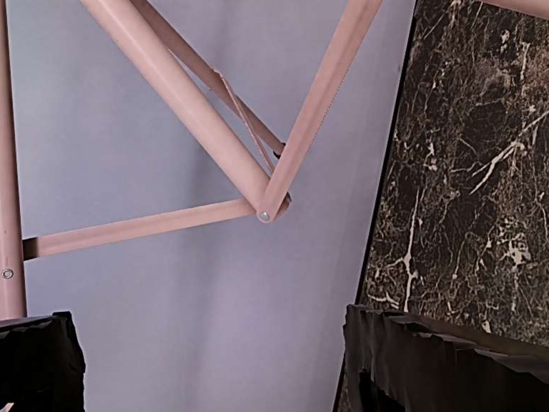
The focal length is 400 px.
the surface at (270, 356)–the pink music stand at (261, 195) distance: 20 inches
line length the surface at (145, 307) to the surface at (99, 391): 5 inches
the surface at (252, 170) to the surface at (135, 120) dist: 15 inches
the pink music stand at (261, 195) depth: 9 inches
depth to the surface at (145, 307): 23 inches
